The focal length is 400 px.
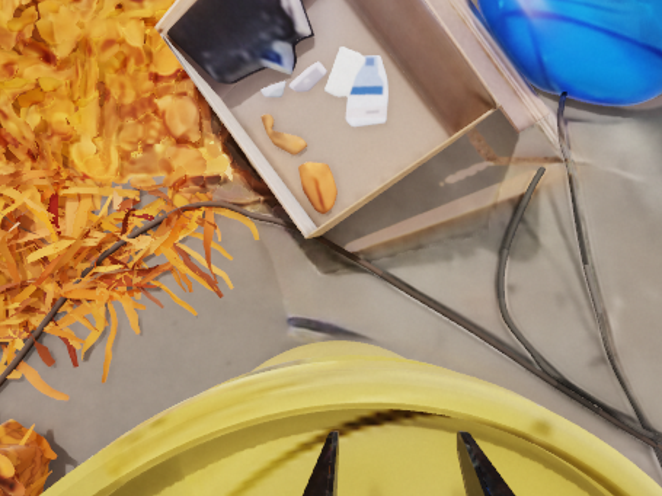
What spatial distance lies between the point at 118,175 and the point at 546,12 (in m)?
0.520

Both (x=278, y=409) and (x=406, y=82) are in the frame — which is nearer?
(x=278, y=409)

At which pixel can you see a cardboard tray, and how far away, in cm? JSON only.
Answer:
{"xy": [460, 66], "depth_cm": 32.9}

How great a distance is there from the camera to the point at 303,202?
0.454 metres

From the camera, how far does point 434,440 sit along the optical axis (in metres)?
0.168

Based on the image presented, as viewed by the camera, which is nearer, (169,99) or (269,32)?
(269,32)

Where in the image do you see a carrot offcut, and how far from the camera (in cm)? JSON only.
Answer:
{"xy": [284, 141], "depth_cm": 44.3}

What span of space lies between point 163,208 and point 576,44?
0.504 meters

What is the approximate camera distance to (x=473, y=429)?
169mm

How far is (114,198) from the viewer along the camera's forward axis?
454mm

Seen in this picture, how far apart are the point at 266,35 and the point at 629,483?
440mm

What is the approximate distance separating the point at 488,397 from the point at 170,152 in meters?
0.431

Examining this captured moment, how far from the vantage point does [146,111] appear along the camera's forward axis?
463 mm

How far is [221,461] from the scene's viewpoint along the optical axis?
0.547 ft

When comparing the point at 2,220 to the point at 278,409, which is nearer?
the point at 278,409

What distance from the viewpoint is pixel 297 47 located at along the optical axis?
425mm

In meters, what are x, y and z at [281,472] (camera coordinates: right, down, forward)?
(-0.020, 0.092, 0.167)

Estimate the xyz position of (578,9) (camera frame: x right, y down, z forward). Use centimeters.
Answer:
(28.3, -27.2, 42.8)

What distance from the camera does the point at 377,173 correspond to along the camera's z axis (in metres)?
0.424
